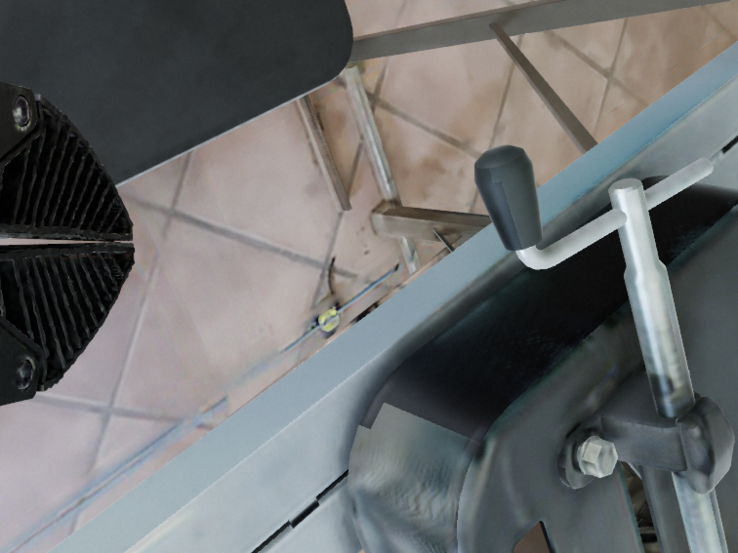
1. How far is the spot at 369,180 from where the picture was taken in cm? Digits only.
148
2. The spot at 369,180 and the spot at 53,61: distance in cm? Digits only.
69
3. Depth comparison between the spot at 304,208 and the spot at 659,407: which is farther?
spot at 304,208
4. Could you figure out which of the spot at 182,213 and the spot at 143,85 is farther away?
spot at 182,213
